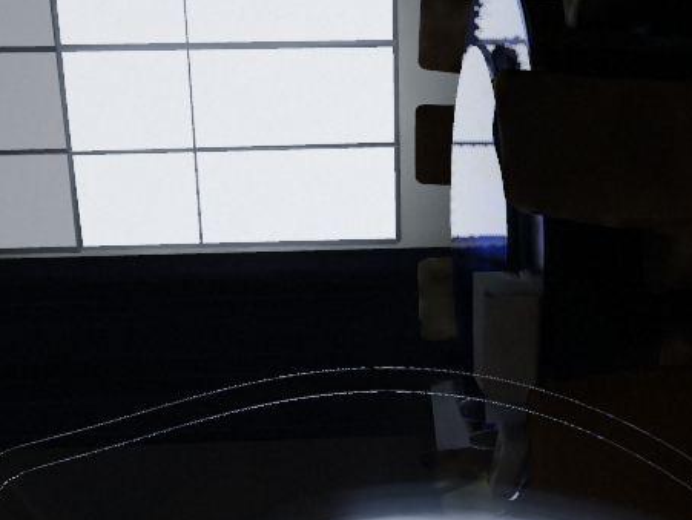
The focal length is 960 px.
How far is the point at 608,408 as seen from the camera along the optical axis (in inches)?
74.98

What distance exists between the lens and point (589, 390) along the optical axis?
190.2cm

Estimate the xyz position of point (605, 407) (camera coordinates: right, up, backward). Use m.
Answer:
(0.526, -0.296, -1.903)

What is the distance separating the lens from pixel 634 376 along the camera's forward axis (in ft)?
6.310

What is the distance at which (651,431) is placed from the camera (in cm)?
191.8

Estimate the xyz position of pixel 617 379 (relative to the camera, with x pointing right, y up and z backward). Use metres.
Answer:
(0.555, -0.243, -1.916)

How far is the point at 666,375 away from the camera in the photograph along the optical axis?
193.3 cm

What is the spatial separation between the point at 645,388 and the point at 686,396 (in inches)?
3.64

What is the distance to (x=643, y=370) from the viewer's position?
193.3 cm

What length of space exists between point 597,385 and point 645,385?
10.3 cm

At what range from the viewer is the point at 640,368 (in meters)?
1.938

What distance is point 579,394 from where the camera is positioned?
1.897 meters

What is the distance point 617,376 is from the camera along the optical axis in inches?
75.53

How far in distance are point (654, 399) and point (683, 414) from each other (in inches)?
2.84

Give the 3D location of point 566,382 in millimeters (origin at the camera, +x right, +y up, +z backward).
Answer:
(447, -246, -1899)
